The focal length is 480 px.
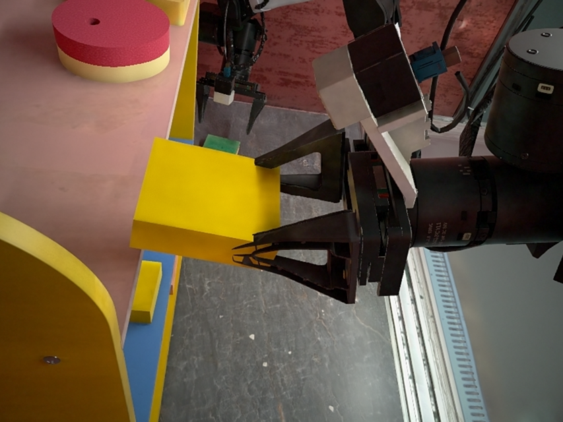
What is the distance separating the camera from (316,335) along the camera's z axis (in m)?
0.761

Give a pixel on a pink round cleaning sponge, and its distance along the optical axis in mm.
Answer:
(121,30), 441 mm

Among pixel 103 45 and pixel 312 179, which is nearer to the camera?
pixel 312 179

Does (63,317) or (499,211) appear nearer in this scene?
(63,317)

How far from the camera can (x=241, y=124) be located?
1075mm

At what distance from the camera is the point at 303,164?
102.3cm

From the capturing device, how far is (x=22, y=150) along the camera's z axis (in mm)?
373

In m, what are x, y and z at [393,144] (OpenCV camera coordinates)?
(0.060, -0.036, 0.254)

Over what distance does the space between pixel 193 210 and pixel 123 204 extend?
0.101 m

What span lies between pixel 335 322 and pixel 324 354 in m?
0.062

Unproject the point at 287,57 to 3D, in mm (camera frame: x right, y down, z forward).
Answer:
(14, -360, 1111)

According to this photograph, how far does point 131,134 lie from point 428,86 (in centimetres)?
94.2

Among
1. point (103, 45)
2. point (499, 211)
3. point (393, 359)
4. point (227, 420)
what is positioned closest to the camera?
point (499, 211)

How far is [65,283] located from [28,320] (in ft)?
0.146

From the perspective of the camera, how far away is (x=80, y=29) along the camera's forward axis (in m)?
0.430

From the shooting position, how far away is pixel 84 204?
34.8 centimetres

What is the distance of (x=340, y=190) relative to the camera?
34.4 cm

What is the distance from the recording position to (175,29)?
52.8 cm
